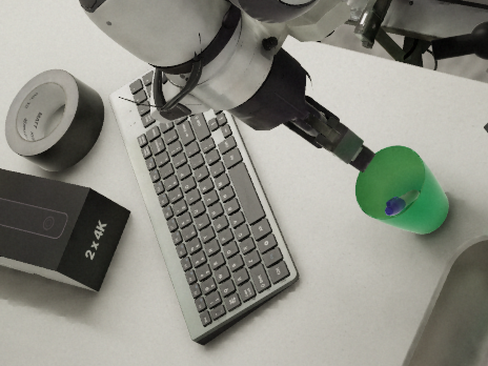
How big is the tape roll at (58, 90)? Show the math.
Actual span ≈ 11.5 cm
Edge pixels: (28, 160), (81, 81)
Span in the image = √((81 - 28)² + (160 - 81)²) = 95 px
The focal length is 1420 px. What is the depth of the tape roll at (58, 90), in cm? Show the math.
Distance = focal length · actual span / span in the image = 1420 · 11.5 / 95 = 171.9 cm
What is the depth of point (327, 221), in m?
1.50
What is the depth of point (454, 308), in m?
1.44
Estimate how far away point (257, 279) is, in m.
1.50
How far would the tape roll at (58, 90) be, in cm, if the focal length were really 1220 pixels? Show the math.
Distance = focal length · actual span / span in the image = 1220 · 11.5 / 95 = 147.7 cm
